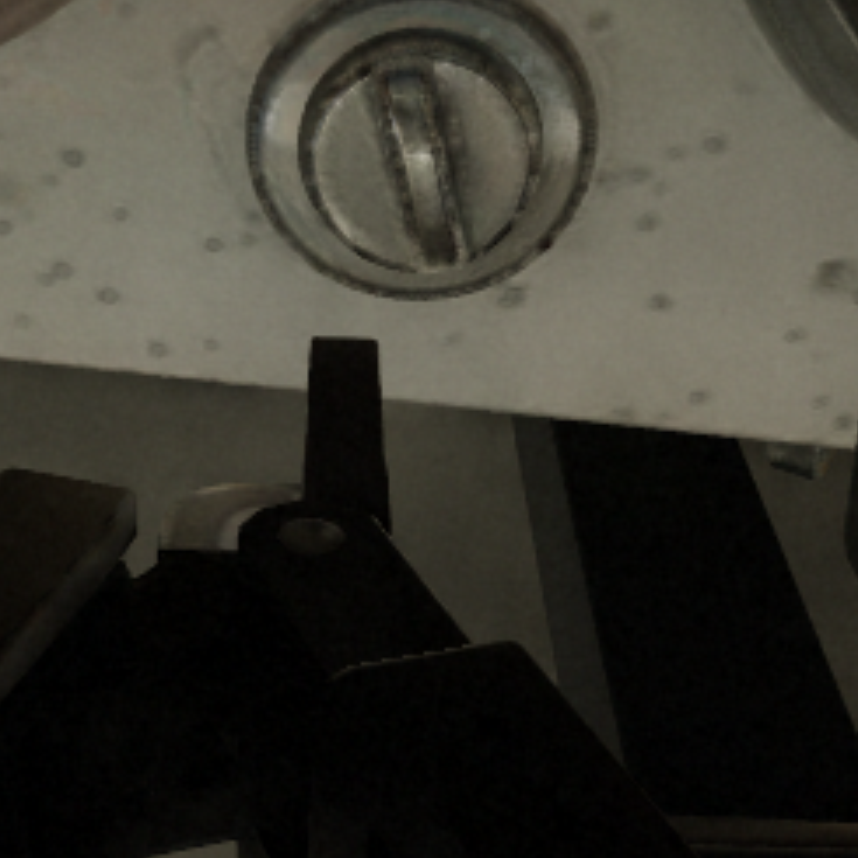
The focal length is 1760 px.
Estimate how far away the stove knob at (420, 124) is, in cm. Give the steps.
Actual span ≈ 3.7 cm
Endpoints: (420, 28), (420, 272)
Span in the image = 272 - 28 = 244 px
Distance from the camera = focal length * actual span / span in the image = 1760 * 3.7 / 244 = 26.7 cm
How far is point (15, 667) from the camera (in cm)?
10.5
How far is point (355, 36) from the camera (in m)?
0.26
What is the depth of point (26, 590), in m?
0.11
